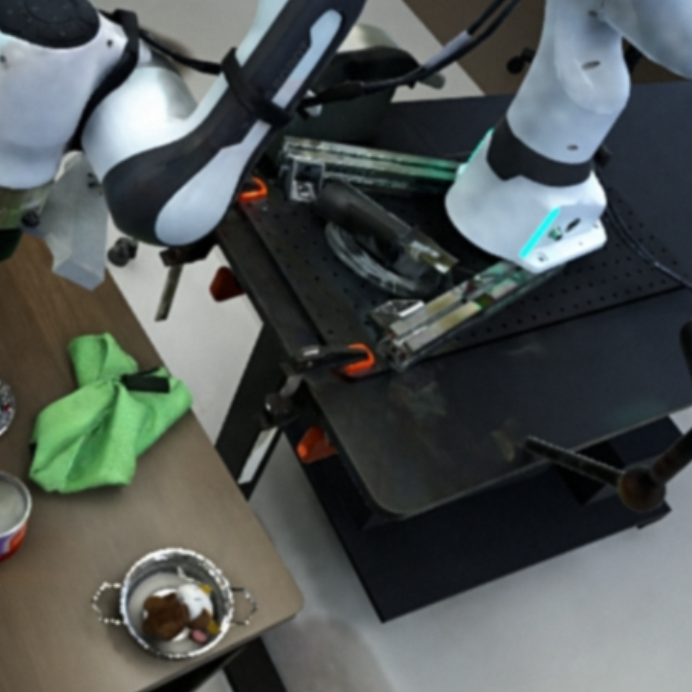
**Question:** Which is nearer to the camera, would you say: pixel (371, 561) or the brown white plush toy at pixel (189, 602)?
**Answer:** the brown white plush toy at pixel (189, 602)

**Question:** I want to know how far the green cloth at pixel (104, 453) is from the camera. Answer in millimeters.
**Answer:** ~854 mm

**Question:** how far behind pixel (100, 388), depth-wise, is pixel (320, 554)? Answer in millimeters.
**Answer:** ~827 mm

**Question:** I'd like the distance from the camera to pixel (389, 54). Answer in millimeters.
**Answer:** ~1131 mm

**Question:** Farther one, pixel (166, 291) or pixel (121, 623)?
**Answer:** pixel (166, 291)

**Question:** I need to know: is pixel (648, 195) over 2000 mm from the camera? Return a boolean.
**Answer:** false

